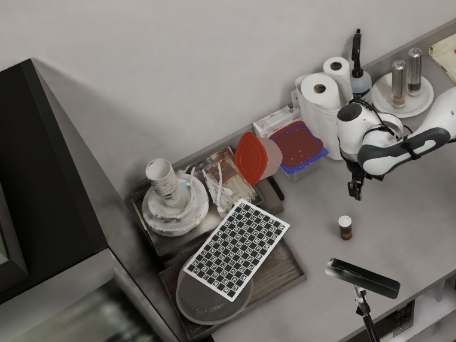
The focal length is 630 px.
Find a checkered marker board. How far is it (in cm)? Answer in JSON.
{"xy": [227, 250], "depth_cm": 195.3}
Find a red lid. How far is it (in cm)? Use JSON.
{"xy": [305, 145], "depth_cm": 217.1}
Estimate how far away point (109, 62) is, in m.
1.77
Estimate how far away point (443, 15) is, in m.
2.36
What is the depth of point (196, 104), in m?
2.06
